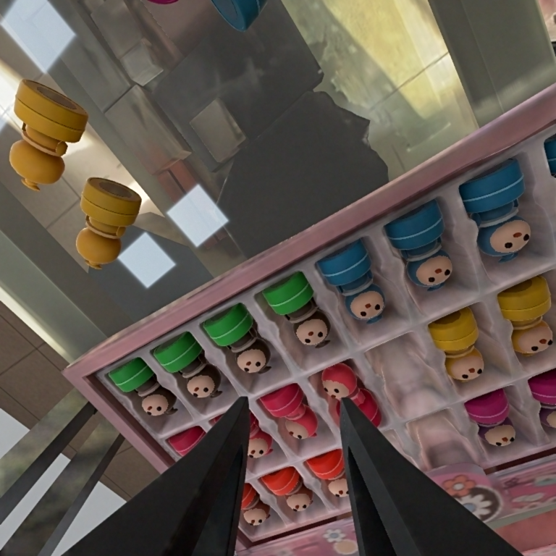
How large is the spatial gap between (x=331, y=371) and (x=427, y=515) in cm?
10.0

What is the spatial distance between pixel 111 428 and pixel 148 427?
0.517 m

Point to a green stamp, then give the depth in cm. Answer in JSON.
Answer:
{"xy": [255, 347], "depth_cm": 13.9}

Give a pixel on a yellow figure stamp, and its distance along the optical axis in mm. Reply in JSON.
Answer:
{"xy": [36, 151], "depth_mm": 115}

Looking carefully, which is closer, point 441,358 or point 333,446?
point 441,358

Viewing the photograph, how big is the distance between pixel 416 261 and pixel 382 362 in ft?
0.205

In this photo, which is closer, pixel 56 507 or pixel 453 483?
pixel 453 483

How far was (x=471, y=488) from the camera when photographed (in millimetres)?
156

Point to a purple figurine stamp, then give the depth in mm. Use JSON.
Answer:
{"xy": [494, 434], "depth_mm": 147}

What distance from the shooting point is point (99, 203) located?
4.50 inches

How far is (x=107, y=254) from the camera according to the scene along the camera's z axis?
129 mm

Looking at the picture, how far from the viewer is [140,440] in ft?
0.513

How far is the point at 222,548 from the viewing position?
0.235 ft

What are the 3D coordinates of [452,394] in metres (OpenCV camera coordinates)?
(0.090, 0.060, 0.143)

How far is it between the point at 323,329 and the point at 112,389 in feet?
0.394

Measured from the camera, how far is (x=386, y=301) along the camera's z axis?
141mm

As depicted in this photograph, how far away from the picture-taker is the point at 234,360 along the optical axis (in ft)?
0.488

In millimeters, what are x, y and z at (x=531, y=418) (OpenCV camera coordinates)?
(134, 74, 145)

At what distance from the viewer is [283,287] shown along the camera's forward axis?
12.0cm

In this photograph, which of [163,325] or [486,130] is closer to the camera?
[486,130]
